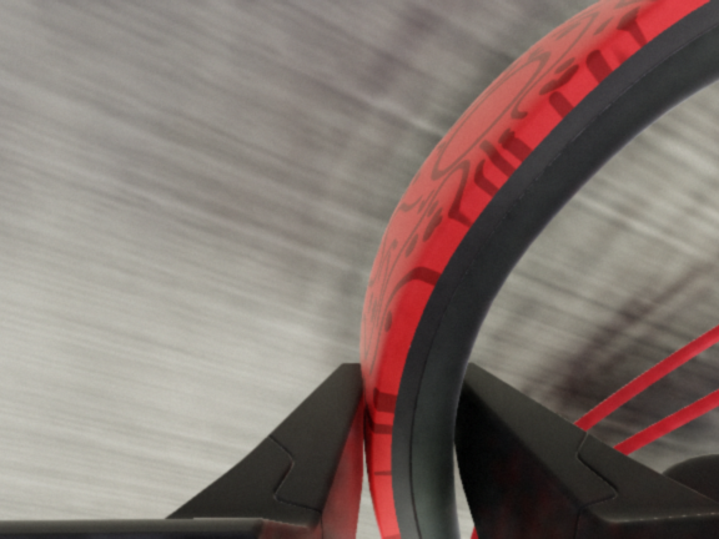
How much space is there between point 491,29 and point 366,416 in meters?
0.083

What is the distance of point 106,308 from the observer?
0.424 feet

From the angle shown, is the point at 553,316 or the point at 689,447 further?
the point at 689,447

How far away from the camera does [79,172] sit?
0.381ft

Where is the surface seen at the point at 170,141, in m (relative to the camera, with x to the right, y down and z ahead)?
(-0.039, -0.026, 0.116)

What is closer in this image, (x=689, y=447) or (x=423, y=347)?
(x=423, y=347)

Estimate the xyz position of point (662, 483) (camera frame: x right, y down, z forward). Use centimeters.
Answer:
(3.4, 2.4, 6.3)

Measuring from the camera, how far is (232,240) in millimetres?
127

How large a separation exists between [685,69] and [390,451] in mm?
66

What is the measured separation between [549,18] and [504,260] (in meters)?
0.068

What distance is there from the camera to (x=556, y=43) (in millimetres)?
87

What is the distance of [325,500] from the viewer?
0.060 meters

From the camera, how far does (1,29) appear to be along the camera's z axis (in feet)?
0.340

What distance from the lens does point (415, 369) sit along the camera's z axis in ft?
0.268

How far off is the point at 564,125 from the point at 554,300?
85 mm

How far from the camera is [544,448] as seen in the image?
0.071 m

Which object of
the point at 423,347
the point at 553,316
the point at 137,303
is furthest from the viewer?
the point at 553,316
